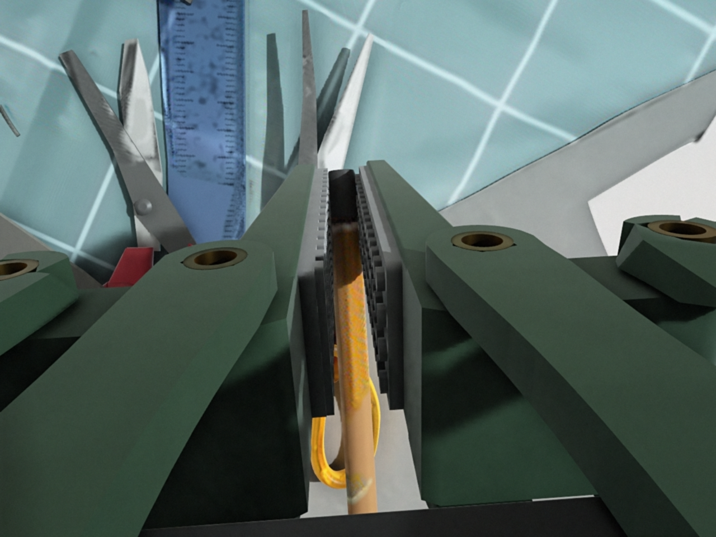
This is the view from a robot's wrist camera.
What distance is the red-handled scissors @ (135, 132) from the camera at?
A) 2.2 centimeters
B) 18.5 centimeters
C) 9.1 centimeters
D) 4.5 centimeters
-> B
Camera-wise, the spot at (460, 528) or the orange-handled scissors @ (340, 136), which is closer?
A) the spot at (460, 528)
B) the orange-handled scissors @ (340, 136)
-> A
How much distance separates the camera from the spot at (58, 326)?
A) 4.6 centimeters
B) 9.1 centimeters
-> A
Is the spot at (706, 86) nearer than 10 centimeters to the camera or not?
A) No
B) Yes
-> A
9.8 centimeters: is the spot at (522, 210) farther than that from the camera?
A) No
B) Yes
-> B
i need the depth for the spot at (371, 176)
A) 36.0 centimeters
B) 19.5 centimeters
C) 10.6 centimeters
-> C
